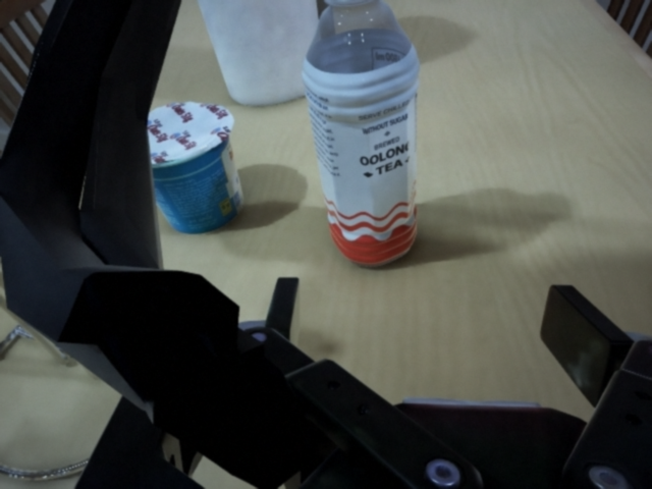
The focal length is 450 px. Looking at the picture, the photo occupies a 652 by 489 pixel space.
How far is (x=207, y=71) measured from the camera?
2.137 feet

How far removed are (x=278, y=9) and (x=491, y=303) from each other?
1.222 feet

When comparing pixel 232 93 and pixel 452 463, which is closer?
pixel 452 463

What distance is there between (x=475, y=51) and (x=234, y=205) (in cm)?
39.1

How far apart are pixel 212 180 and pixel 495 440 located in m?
0.322

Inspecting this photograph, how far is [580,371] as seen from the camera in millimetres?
133

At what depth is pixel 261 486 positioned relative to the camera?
16 millimetres

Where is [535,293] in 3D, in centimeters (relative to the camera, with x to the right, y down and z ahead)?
(14.4, 3.4, 31.0)

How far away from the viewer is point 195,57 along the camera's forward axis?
0.696 meters

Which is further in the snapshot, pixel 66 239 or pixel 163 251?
pixel 163 251

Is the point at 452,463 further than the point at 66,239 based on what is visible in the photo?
Yes

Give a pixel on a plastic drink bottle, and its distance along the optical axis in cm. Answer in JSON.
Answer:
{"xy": [351, 102], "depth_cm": 24.4}

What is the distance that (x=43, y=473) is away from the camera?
263 mm

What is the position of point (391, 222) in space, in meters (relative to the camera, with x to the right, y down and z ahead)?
(0.046, -0.015, 0.315)

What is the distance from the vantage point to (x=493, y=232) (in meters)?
0.356

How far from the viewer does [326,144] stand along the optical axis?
0.905 ft

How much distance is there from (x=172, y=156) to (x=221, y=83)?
0.319m

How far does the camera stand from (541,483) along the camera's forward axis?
7.7 centimetres
